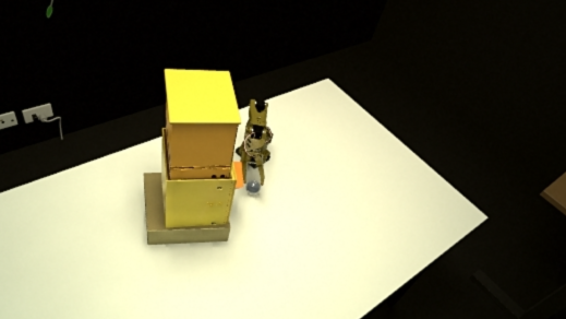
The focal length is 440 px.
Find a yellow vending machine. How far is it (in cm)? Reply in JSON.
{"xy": [194, 155], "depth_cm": 105.9}
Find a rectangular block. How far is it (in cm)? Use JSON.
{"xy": [151, 179], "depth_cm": 134.9}
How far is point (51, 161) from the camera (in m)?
2.341
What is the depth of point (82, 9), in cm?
204.0
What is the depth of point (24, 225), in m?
1.249
